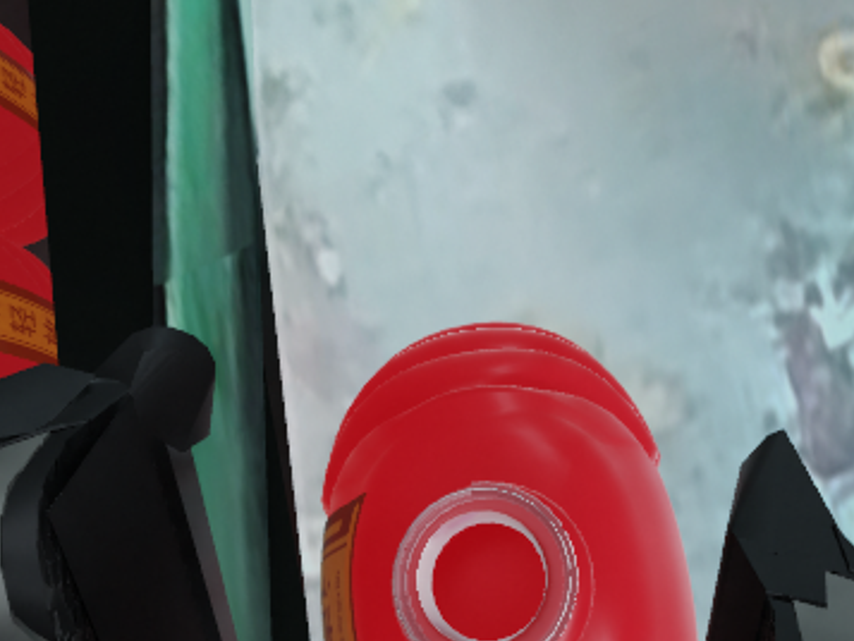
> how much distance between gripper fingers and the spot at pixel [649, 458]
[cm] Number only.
6.9
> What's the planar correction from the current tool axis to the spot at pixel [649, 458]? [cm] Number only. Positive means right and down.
(3.3, 3.7)
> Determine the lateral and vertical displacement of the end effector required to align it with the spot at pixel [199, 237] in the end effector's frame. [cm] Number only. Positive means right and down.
(-11.3, 3.8)
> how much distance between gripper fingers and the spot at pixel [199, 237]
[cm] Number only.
21.3
